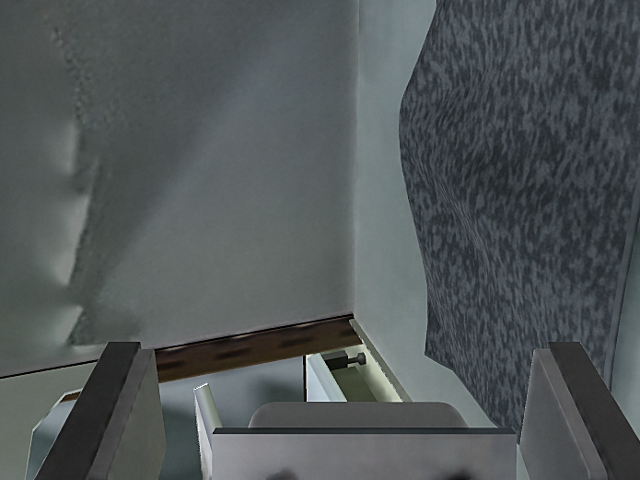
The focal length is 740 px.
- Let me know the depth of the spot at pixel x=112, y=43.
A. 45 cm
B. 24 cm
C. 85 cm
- A. 45 cm
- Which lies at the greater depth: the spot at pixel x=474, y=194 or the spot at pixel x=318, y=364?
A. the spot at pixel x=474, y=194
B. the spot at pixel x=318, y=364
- B. the spot at pixel x=318, y=364
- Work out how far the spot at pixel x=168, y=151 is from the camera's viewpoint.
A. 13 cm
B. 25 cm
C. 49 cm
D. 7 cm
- C. 49 cm
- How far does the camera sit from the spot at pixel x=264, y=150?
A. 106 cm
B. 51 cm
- B. 51 cm
